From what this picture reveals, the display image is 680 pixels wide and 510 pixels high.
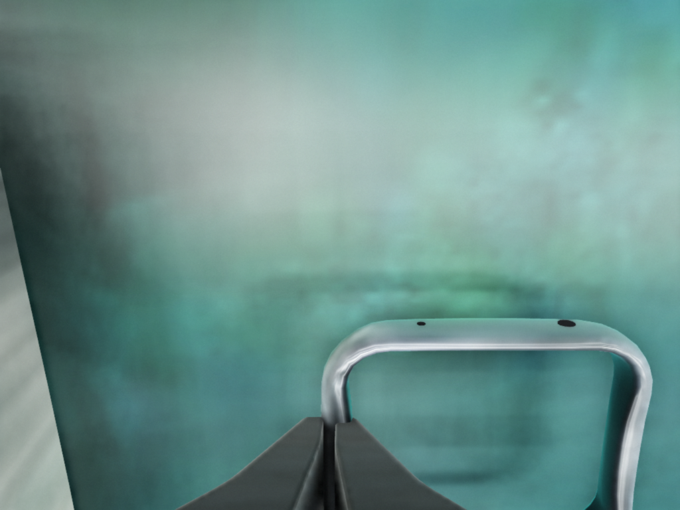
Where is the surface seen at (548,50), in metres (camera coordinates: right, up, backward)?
(0.030, 0.030, -0.088)

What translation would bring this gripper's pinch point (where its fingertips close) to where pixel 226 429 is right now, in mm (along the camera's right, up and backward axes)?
(-18, 0, -13)

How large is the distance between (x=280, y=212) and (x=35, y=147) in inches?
1.48

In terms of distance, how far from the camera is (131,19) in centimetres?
8.6

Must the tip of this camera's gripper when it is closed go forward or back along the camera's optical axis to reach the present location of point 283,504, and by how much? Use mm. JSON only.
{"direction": "back", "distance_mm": 42}

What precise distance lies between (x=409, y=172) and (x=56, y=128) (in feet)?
0.174

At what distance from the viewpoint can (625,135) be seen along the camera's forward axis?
0.091m

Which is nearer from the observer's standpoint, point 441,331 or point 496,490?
point 441,331

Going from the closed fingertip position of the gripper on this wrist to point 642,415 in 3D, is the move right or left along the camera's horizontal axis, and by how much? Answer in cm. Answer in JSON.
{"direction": "right", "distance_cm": 4.3}

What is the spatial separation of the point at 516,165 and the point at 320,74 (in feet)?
0.107

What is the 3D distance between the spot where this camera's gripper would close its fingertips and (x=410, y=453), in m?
0.021

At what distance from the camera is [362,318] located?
0.325 ft

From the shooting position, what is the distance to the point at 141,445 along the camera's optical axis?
0.105 metres

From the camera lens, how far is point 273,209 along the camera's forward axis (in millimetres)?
94

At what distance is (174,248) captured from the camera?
95 mm

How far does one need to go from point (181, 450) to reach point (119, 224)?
0.041 m

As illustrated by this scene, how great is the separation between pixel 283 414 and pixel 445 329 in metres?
0.037

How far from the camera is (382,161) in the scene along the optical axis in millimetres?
92

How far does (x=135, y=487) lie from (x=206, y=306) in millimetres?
37

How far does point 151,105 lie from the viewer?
0.292 feet

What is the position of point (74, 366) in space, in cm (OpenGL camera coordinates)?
(-4.4, -1.9, -10.1)

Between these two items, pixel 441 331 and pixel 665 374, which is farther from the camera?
pixel 665 374

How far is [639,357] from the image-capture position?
8.0cm

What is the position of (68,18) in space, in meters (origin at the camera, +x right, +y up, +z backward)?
(-0.038, 0.033, -0.085)

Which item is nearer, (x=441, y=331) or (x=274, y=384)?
(x=441, y=331)
